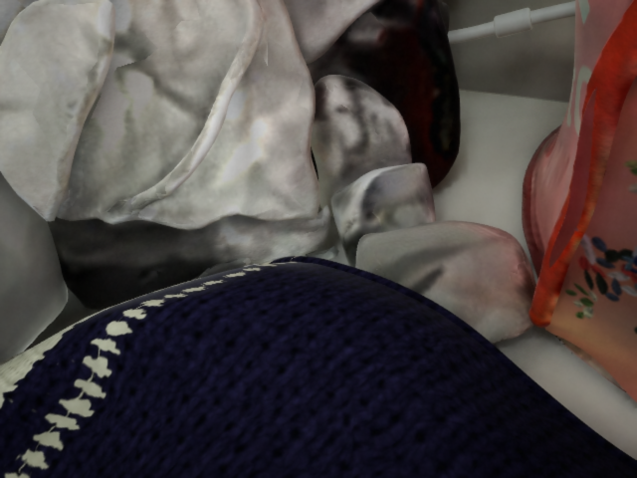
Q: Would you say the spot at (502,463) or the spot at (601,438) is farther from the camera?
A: It would be the spot at (601,438).
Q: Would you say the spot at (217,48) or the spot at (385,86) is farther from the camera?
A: It would be the spot at (385,86).
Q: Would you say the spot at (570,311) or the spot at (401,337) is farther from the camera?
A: It would be the spot at (570,311).
